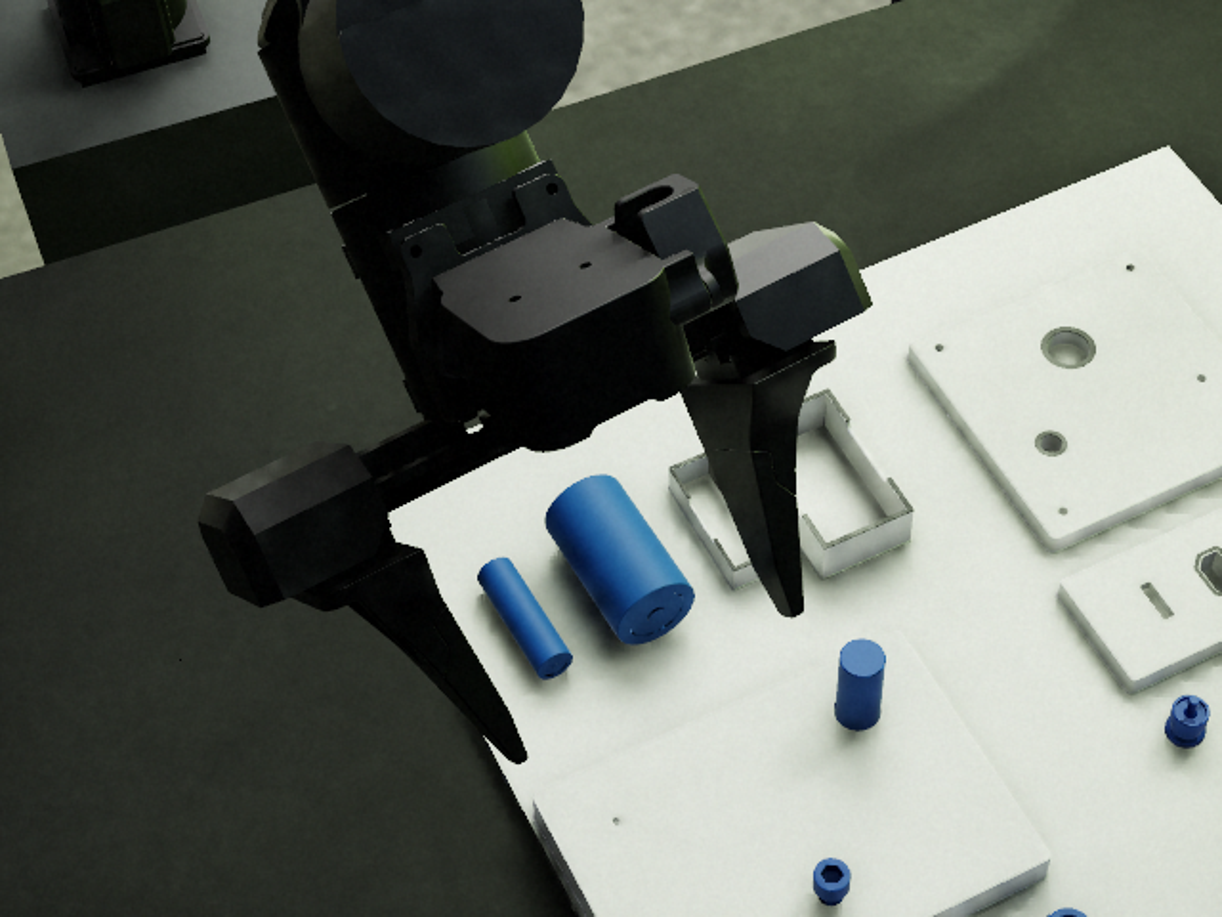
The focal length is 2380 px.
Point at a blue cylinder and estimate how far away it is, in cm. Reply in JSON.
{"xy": [867, 677], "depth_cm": 81.9}
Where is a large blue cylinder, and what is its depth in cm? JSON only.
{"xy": [606, 528], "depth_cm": 88.0}
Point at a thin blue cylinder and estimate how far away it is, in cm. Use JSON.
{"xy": [516, 608], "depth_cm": 88.2}
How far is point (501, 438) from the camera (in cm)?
64.3
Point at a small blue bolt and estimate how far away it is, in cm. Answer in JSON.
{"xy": [837, 872], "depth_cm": 80.3}
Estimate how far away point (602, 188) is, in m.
1.035
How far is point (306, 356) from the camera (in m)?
0.985
